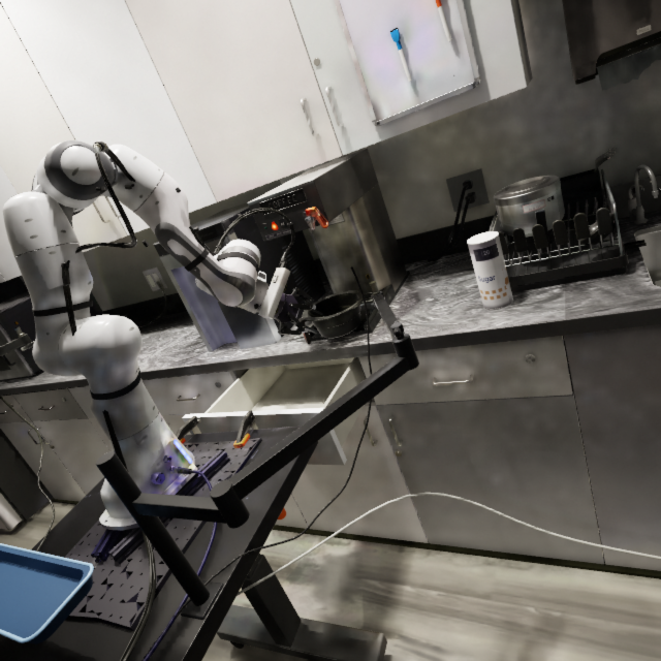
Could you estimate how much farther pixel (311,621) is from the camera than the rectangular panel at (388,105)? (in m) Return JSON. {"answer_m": 0.18}
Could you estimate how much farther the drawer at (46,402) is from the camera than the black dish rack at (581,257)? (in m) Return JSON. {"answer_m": 0.97}
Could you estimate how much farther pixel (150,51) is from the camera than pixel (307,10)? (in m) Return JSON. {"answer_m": 0.22}
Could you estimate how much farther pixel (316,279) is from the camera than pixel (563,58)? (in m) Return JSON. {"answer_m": 0.46}
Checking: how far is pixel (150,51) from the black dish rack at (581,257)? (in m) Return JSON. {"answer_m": 1.38}
